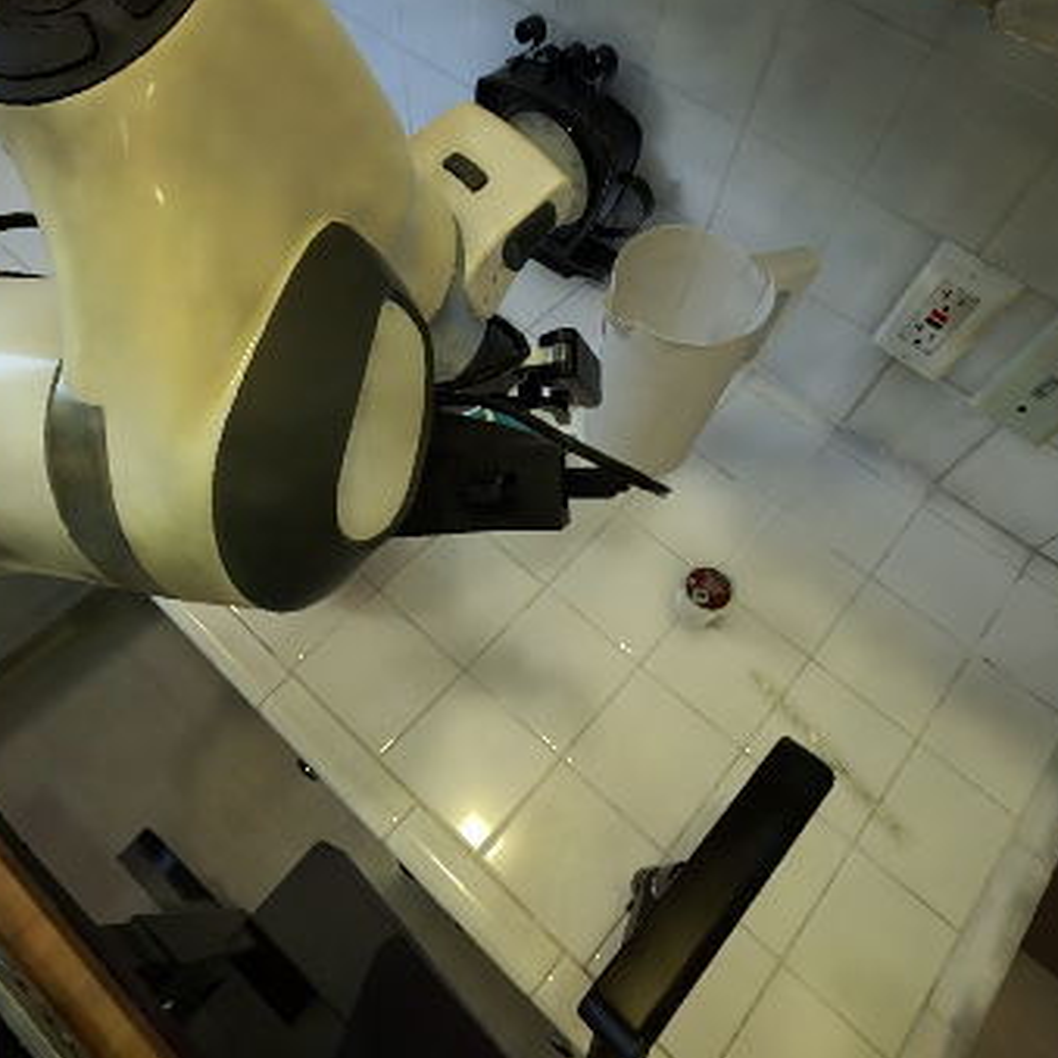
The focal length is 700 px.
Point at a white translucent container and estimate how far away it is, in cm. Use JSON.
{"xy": [675, 304], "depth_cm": 65.4}
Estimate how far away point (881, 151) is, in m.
0.556
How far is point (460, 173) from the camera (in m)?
0.280
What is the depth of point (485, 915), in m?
0.532
